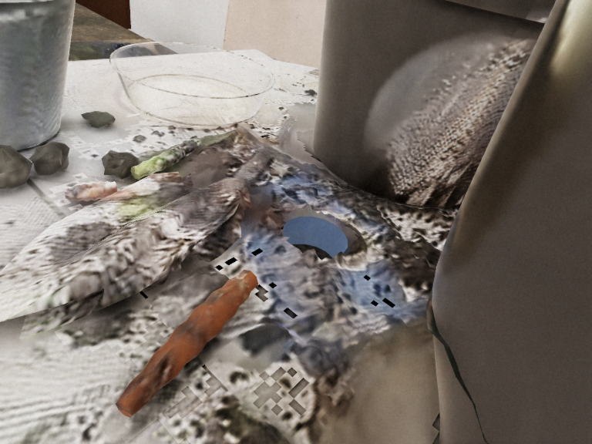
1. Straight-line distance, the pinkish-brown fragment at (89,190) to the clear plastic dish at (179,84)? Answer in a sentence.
The distance is about 8.3 inches.
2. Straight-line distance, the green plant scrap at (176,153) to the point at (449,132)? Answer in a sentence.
The distance is about 7.1 inches.
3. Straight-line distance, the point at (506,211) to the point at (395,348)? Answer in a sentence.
The distance is about 4.3 inches.
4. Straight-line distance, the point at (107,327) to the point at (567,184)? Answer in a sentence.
The distance is about 6.5 inches.
